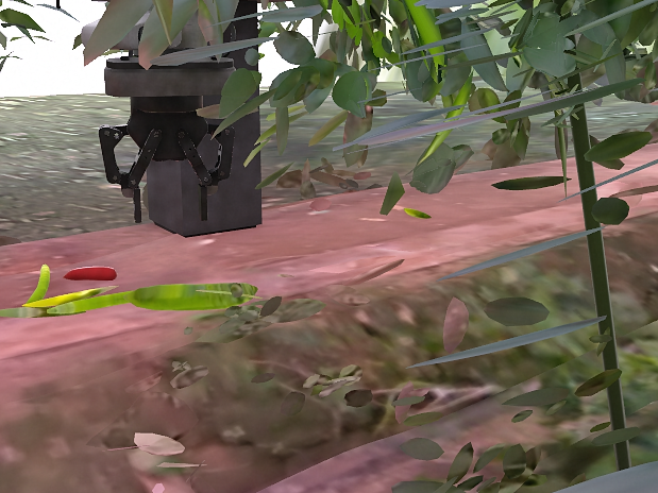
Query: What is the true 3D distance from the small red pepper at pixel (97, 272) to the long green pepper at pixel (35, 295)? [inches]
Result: 3.7 inches
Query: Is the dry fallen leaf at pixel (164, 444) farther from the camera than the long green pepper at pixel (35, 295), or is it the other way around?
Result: the long green pepper
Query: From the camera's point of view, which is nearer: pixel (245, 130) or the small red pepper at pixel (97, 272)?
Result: the small red pepper at pixel (97, 272)
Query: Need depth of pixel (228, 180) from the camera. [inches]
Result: 45.0 inches
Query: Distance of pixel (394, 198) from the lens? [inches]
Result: 18.5 inches
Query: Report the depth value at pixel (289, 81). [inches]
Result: 19.9 inches
